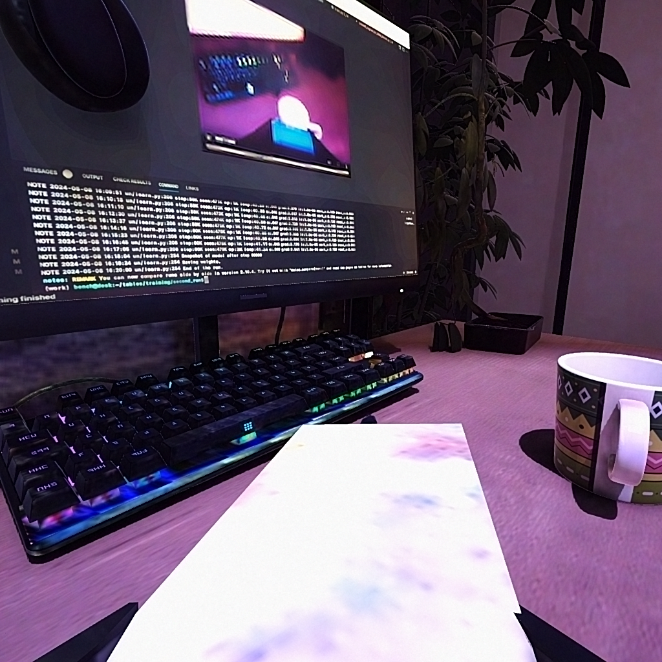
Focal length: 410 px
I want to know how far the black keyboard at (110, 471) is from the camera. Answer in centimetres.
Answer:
23.1cm.
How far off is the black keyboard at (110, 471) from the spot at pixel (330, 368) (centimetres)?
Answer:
21.0cm.
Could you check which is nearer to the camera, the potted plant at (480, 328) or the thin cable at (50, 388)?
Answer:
The thin cable.
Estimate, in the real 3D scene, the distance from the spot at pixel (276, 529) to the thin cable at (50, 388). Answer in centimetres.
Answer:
30.4cm.
